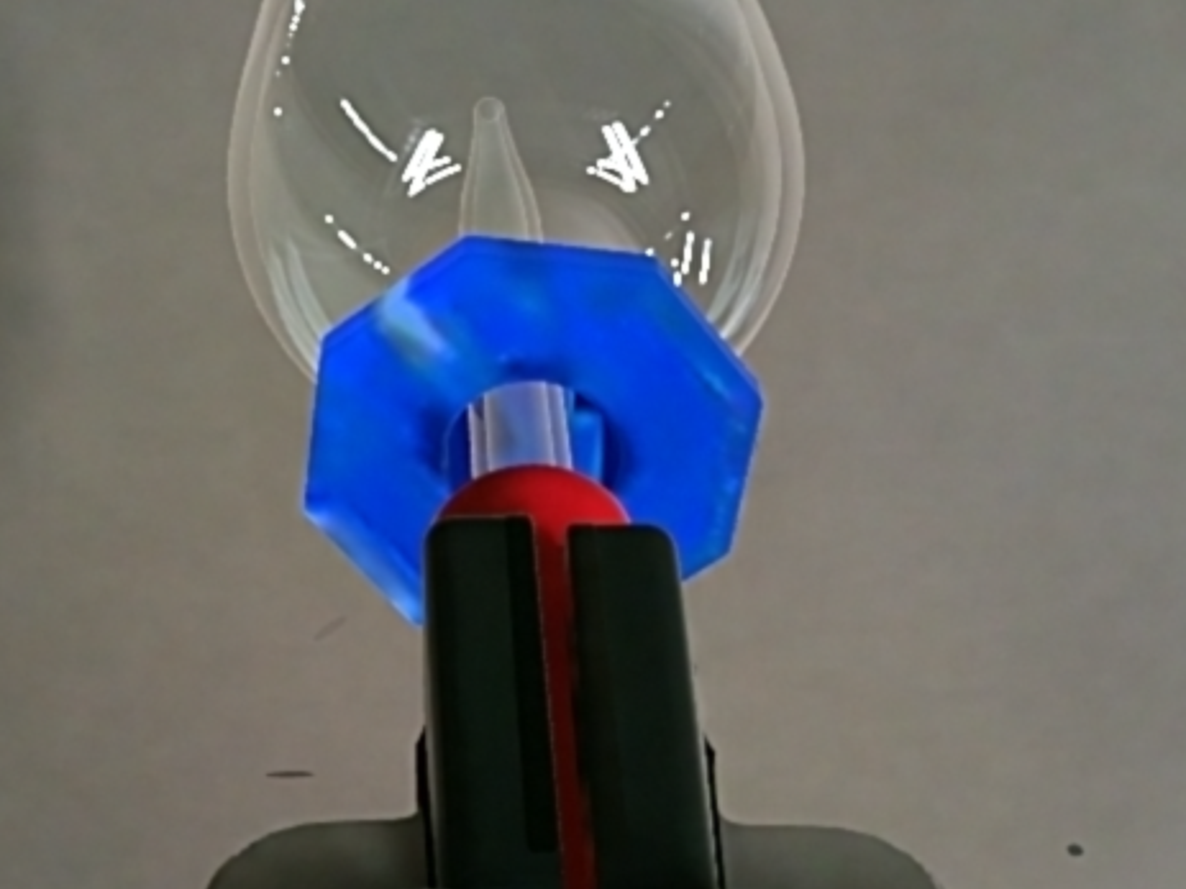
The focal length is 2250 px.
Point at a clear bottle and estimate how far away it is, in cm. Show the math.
Location: (467, 119)
Opposite edges: (235, 239), (801, 145)
Span in pixels = √((801 - 235)² + (239 - 145)²) = 574 px
Physical span ≈ 5.4 cm
Depth = focal length · physical span / span in pixels = 2250 · 5.4 / 574 = 21.2 cm
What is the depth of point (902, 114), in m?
0.278
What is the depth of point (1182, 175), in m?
0.282
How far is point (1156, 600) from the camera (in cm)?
31.6
